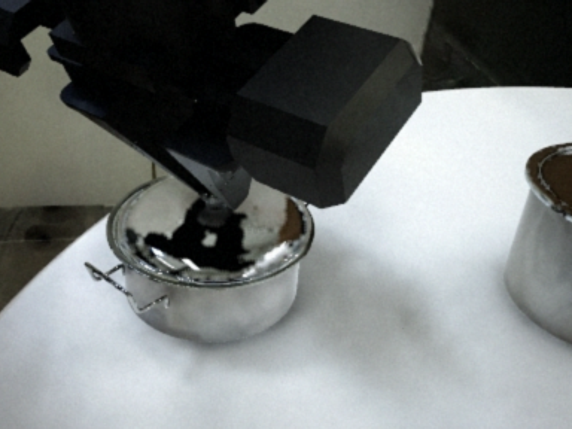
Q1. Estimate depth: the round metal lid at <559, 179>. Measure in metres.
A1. 0.31

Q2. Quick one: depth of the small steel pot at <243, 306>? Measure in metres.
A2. 0.28

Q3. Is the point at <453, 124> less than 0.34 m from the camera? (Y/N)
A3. N.

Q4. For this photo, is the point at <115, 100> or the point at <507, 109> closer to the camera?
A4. point at <115, 100>

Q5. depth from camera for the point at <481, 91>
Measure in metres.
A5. 0.58

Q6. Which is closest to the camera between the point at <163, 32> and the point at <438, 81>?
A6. point at <163, 32>

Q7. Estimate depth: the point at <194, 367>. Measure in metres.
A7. 0.28

